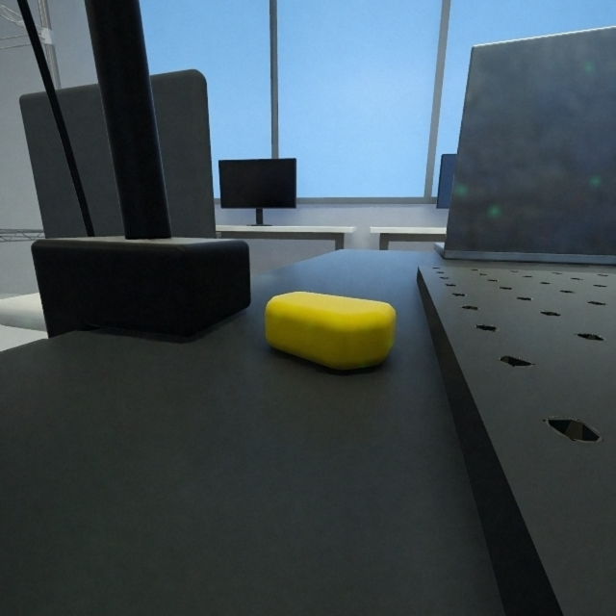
Is point (44, 240) further back in the scene than point (351, 332)? Answer yes or no.
Yes.
depth from camera for point (518, 335)
I need it in cm.
About 8.8 centimeters.
How far does the camera sit from point (148, 322), in cm?
About 11.3 centimeters.
Depth to point (215, 354), please. I need it in cm.
About 10.3 centimeters.
Of point (202, 448) and point (282, 341), which is a longer way from the camera?
Point (282, 341).
